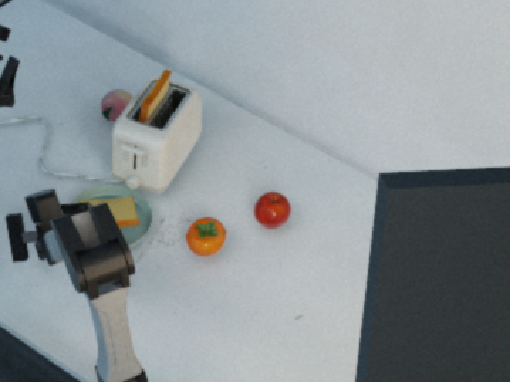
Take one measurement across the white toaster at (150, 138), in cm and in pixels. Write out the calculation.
True size ≈ 25.1 cm
Edge pixels: (124, 181), (185, 85)
Size in pixels = sqrt((185 - 124)^2 + (181 - 85)^2) = 114 px
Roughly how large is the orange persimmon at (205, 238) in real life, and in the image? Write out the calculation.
True size ≈ 8.5 cm
Edge pixels: (205, 217), (205, 257)
Size in pixels = 257 - 217 = 40 px
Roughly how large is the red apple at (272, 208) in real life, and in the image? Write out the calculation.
True size ≈ 8.1 cm
Edge pixels: (272, 192), (272, 229)
Size in pixels = 229 - 192 = 37 px
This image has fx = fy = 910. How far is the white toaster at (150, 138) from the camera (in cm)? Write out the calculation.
Distance from the camera = focal length * true size / size in pixels = 910 * 25.1 / 114 = 200.4 cm
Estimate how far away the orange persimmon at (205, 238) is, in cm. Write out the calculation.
Distance from the camera = focal length * true size / size in pixels = 910 * 8.5 / 40 = 193.4 cm
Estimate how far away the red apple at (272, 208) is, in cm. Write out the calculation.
Distance from the camera = focal length * true size / size in pixels = 910 * 8.1 / 37 = 199.2 cm
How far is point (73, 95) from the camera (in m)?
2.178
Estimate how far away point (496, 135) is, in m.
1.842
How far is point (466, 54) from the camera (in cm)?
176.4
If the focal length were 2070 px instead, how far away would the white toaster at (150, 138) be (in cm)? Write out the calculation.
Distance from the camera = focal length * true size / size in pixels = 2070 * 25.1 / 114 = 455.8 cm
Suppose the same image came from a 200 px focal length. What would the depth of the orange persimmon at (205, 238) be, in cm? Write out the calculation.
Distance from the camera = focal length * true size / size in pixels = 200 * 8.5 / 40 = 42.5 cm
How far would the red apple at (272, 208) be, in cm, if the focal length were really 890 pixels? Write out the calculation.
Distance from the camera = focal length * true size / size in pixels = 890 * 8.1 / 37 = 194.8 cm
